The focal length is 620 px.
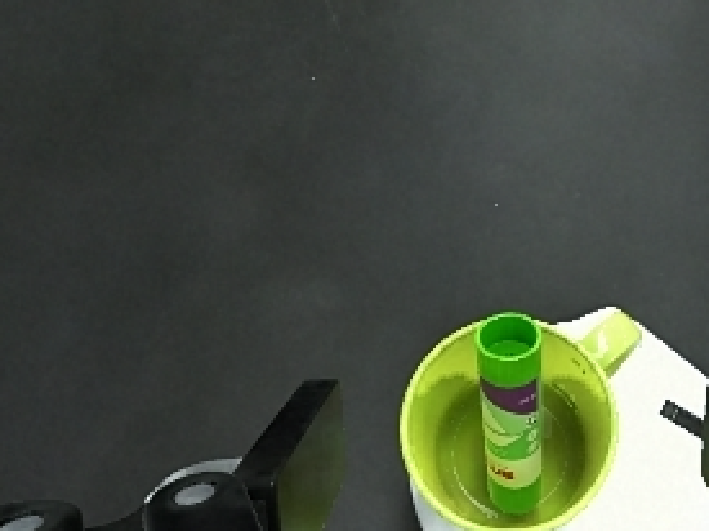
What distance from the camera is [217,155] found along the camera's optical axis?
47.0cm

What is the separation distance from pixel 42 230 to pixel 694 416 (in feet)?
1.408

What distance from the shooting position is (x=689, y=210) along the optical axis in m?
0.367

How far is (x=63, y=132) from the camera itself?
50.9 cm

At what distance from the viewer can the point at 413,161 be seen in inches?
16.99

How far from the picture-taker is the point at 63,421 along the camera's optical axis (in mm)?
412

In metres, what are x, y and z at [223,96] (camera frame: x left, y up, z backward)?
(0.086, 0.124, -0.492)

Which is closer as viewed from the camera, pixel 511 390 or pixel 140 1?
pixel 511 390

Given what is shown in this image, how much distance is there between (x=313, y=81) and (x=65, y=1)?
0.225m

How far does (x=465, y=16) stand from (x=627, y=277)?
24.6cm

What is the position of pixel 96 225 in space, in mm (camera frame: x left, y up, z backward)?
(159, 26, -467)

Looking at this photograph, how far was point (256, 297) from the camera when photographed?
1.365 feet

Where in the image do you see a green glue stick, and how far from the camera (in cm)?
(504, 416), 24.5 cm

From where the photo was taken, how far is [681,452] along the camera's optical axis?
0.295 m

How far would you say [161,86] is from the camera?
50.9 centimetres

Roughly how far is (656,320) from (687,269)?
4.1 centimetres
